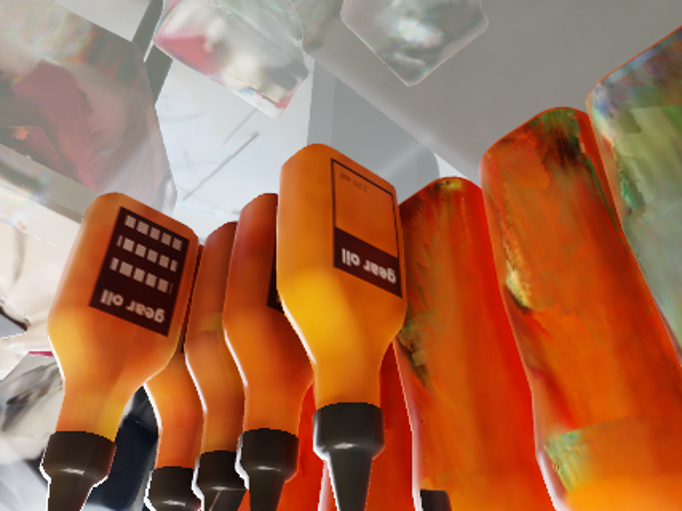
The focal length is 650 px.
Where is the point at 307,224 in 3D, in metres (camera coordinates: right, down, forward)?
(-0.013, -0.012, 0.257)

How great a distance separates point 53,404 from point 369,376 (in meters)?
1.46

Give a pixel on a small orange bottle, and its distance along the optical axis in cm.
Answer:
(331, 262), 24.8 cm

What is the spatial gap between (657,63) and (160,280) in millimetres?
226

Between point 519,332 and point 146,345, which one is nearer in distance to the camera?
point 519,332

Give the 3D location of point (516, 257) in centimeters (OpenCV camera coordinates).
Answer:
(6.5, 0.1, 23.9)

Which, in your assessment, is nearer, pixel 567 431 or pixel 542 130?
pixel 567 431

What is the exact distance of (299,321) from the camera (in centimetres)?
24.9

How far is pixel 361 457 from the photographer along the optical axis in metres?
0.22

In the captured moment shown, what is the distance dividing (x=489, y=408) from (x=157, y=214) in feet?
0.60

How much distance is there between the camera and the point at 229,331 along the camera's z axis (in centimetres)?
27.3

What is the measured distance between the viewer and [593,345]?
205mm

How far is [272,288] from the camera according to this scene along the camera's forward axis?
0.911 ft

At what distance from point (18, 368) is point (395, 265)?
5.204 feet

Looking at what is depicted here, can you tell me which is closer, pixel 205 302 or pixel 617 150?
pixel 617 150

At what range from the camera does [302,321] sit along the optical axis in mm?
248

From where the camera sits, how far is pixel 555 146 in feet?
0.82

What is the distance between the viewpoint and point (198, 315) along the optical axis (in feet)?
0.98
